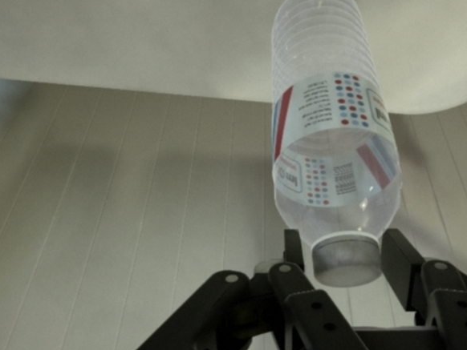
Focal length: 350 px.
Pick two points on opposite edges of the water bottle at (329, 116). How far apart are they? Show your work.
True size ~ 5.8 cm
Edges: (272, 125), (386, 109)
Size in the image = sqrt((386 - 272)**2 + (125 - 109)**2) = 115 px
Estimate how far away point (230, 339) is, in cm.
12.0
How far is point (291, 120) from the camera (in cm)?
16.6
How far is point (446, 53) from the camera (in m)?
0.273
